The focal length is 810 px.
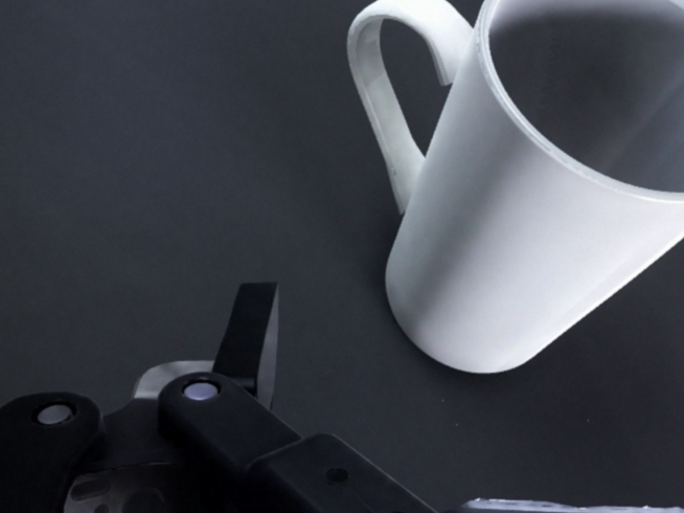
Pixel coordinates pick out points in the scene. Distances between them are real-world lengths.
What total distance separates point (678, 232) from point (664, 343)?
129 mm

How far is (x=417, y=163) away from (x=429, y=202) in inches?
1.90

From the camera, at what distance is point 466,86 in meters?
0.214

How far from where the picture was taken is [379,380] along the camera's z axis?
0.956 feet

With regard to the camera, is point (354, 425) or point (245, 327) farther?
point (354, 425)

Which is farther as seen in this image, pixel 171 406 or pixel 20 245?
pixel 20 245

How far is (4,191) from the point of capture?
0.982 ft

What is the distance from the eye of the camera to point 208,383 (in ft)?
0.397

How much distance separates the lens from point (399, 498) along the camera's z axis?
3.48 inches

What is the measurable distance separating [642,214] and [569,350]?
0.128m

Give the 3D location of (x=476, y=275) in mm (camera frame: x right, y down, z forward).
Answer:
(41, 6, 244)

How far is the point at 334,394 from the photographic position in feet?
0.936

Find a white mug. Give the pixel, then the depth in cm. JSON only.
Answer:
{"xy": [510, 196], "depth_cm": 21.1}

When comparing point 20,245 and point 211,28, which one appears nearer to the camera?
point 20,245

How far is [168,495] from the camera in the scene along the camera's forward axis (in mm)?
113

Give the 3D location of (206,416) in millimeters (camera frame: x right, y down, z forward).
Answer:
(-18, 21, 109)

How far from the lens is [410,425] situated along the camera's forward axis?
0.285m

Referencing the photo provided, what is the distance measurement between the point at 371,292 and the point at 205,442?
0.681ft
